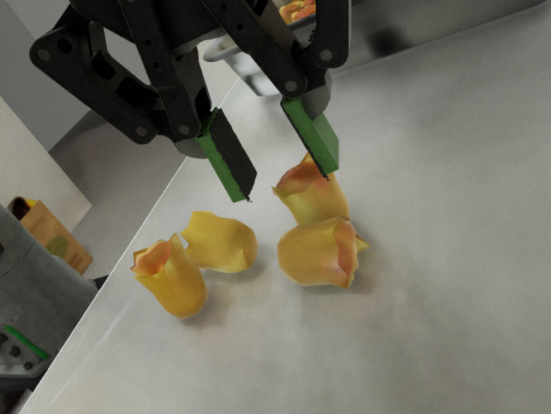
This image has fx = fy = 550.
**What's the distance from my viewpoint to the dumpling seen at (323, 259) (mm)?**
232

**whats closer to the camera the surface at (419, 100) or the surface at (483, 339)**
surface at (483, 339)

**the depth at the surface at (458, 185) (mm)?**
258

**Checking: how far is the surface at (214, 228) from my camera right now (mm)?**
286

**From this vantage point, how far off is the surface at (350, 94) (mm)?**
397

